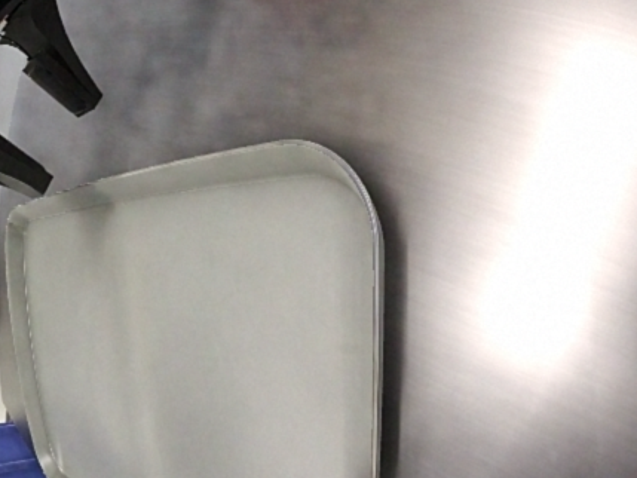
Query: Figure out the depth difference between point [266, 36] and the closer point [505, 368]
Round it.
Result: My estimate is 5cm.
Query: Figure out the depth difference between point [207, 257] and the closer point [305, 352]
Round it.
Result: My estimate is 3cm.
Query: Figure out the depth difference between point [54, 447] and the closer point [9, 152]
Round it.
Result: My estimate is 15cm.
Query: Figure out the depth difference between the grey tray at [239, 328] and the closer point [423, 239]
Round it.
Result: My estimate is 4cm.
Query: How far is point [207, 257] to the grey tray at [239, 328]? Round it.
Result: Roughly 3cm in a straight line.
